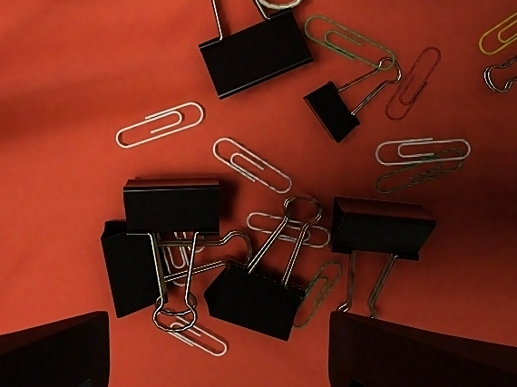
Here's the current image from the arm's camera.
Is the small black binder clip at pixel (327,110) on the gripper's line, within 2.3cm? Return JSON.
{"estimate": false}
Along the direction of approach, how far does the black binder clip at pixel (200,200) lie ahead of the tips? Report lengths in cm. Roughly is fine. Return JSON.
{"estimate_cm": 6}
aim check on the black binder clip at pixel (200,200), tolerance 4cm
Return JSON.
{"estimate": true}
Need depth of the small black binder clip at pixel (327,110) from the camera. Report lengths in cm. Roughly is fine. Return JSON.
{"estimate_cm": 16}
